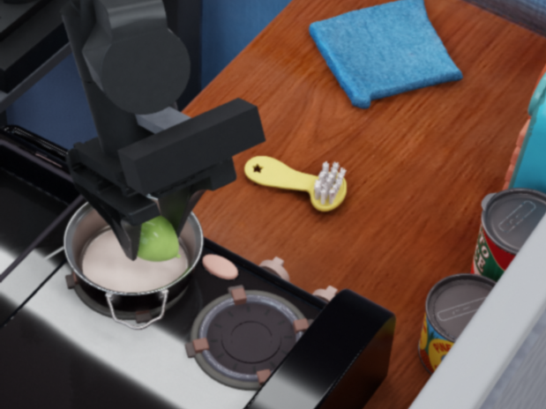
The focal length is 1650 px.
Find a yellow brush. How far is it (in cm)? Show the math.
Location: (326, 186)
Endpoints: (251, 180), (346, 187)
Size in pixels = sqrt((346 - 251)^2 + (187 - 180)^2) = 95 px
True size ≈ 7.9 cm
Distance from the camera = focal length * true size / size in pixels = 1650 * 7.9 / 95 = 137.2 cm
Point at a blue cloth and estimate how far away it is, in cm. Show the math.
Location: (411, 47)
Endpoints: (329, 68), (438, 35)
Size in pixels = sqrt((438 - 329)^2 + (68 - 35)^2) = 114 px
True size ≈ 10.7 cm
Distance from the camera = focal length * true size / size in pixels = 1650 * 10.7 / 114 = 154.9 cm
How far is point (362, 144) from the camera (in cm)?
141.0
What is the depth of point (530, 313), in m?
0.937
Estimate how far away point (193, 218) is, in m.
1.219
